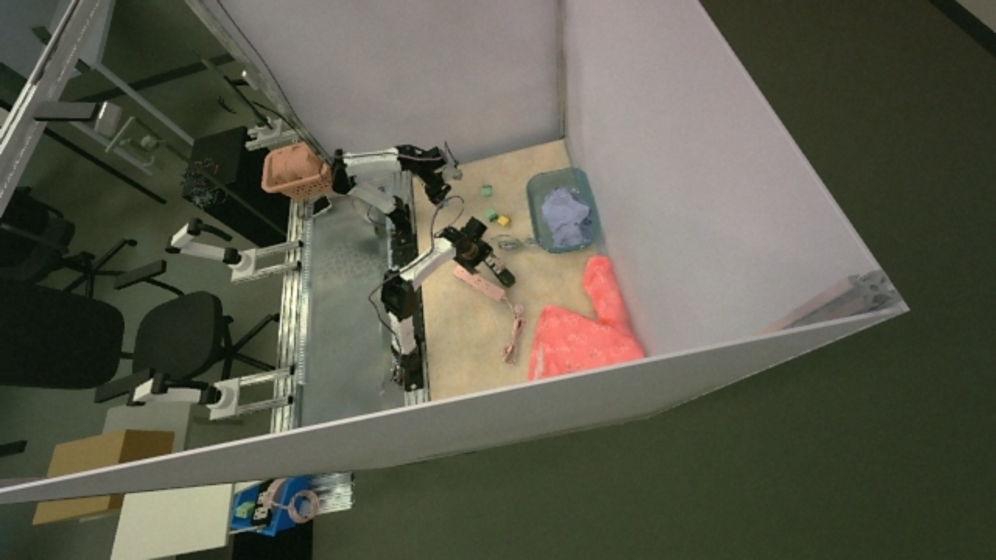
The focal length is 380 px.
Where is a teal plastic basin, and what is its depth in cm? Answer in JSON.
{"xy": [570, 175], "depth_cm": 153.9}
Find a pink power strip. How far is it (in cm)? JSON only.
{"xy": [494, 293], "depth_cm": 142.4}
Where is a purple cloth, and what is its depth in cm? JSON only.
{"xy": [567, 209], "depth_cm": 146.5}
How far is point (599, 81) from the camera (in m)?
1.035
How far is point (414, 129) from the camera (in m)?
1.597
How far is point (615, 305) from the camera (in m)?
1.313
